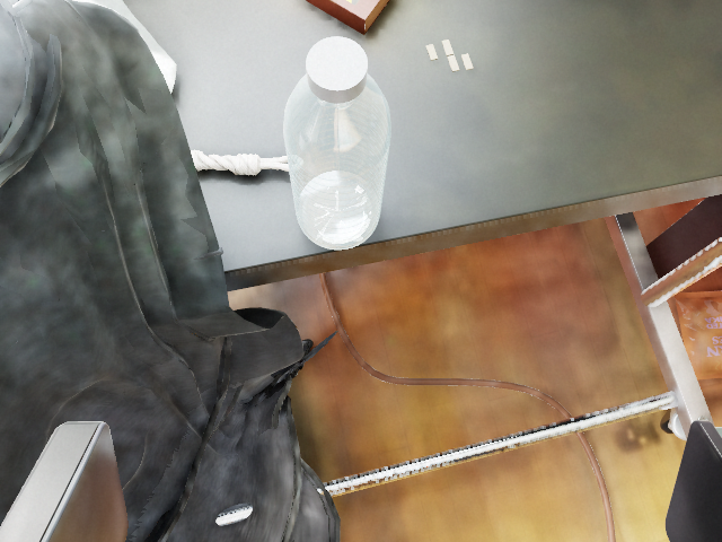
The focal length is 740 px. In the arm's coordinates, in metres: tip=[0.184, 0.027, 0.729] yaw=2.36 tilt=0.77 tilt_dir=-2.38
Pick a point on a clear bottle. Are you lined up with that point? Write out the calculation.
Clear bottle: pixel (346, 185)
Spot straight below the gripper: (349, 486)
Error right in the picture ~ -0.007 m
Error up in the picture ~ 0.156 m
Picture right, in the arm's axes = (cos(yaw), sin(yaw)) = (cos(2.36), sin(2.36)) = (-0.710, 0.704)
Picture up, in the arm's axes = (-sin(yaw), cos(yaw)) = (-0.704, -0.710)
Move = error right * picture right + error up * picture up = -0.007 * (-0.710, 0.704) + 0.156 * (-0.704, -0.710) = (-0.105, -0.116) m
Target = tip + move = (0.184, 0.027) + (-0.105, -0.116) = (0.079, -0.089) m
Length of the move = sqrt((-0.105)**2 + (-0.116)**2) = 0.156 m
Lined up (within 0.02 m)? 0.156 >= 0.02, so no
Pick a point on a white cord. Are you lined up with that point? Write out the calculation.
White cord: pixel (238, 165)
Spot straight below the gripper: (349, 486)
Error right in the picture ~ -0.085 m
Error up in the picture ~ 0.220 m
Picture right, in the arm's axes = (cos(yaw), sin(yaw)) = (cos(2.36), sin(2.36)) = (-0.710, 0.704)
Picture up, in the arm's axes = (-sin(yaw), cos(yaw)) = (-0.704, -0.710)
Move = error right * picture right + error up * picture up = -0.085 * (-0.710, 0.704) + 0.220 * (-0.704, -0.710) = (-0.095, -0.216) m
Target = tip + move = (0.184, 0.027) + (-0.095, -0.216) = (0.089, -0.189) m
Length of the move = sqrt((-0.095)**2 + (-0.216)**2) = 0.236 m
Lined up (within 0.02 m)? 0.236 >= 0.02, so no
